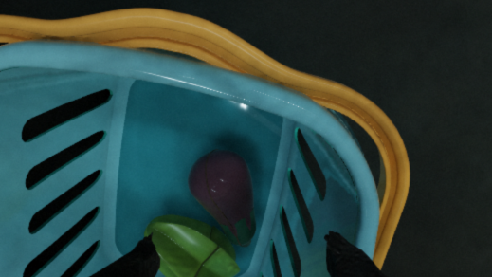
If I'm looking through this camera, how far away is the toy eggplant in cm? Just the number. 23.8
Exceeds 5.4 cm in width: the toy eggplant? no
the depth at the toy star fruit located at (172, 244) in cm? Just the number. 26.0
